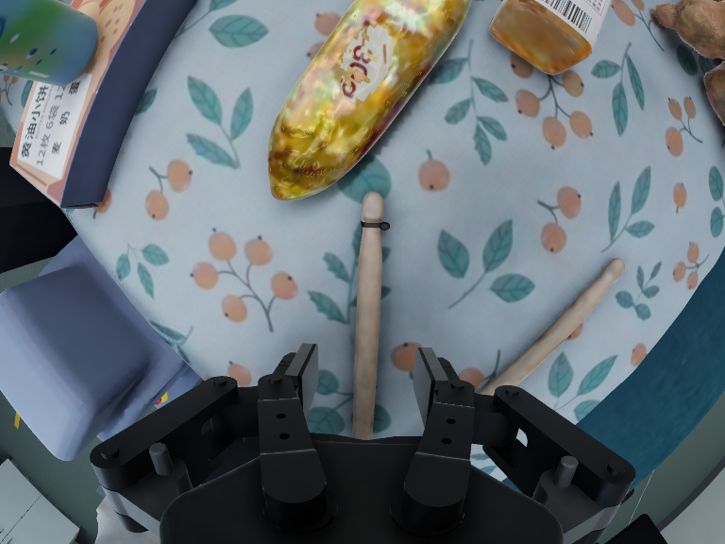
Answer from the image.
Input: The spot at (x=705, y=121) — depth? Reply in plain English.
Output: That's 180 mm.
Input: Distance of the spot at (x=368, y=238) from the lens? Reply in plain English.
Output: Its depth is about 203 mm.
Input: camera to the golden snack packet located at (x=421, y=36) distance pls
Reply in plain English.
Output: Maybe 148 mm.
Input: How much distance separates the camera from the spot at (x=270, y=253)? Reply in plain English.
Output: It's 220 mm away.
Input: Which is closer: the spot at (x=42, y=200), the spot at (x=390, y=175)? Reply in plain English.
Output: That would be the spot at (x=390, y=175).
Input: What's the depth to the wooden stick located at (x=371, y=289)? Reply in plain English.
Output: It's about 209 mm away.
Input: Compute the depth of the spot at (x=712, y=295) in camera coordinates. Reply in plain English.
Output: Approximately 222 mm.
